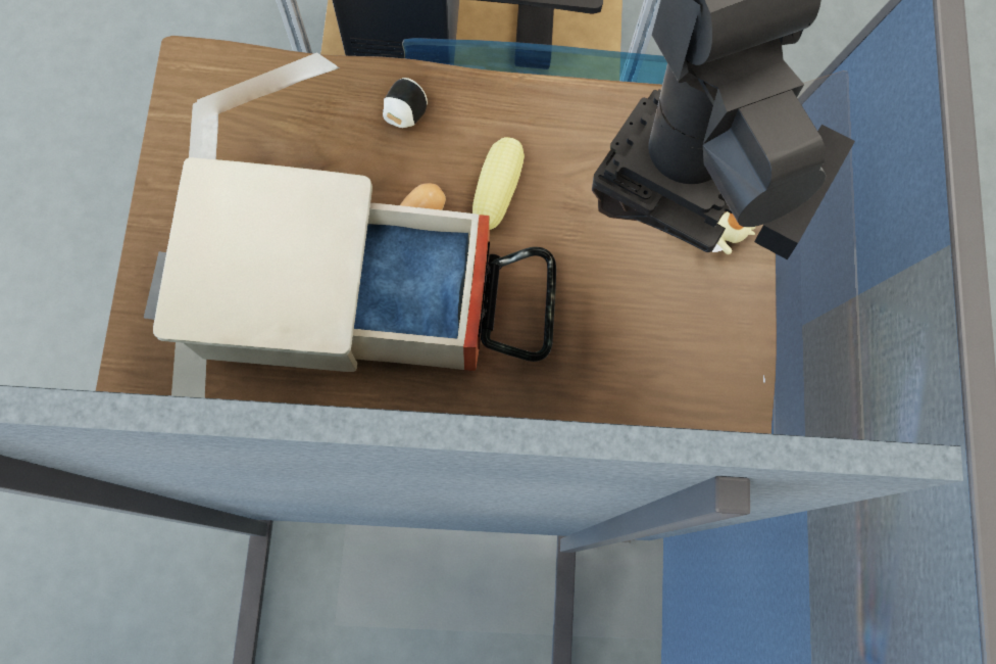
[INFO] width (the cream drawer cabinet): 151 mm
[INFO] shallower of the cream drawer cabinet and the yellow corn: the cream drawer cabinet
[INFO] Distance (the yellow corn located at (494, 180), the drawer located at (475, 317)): 156 mm
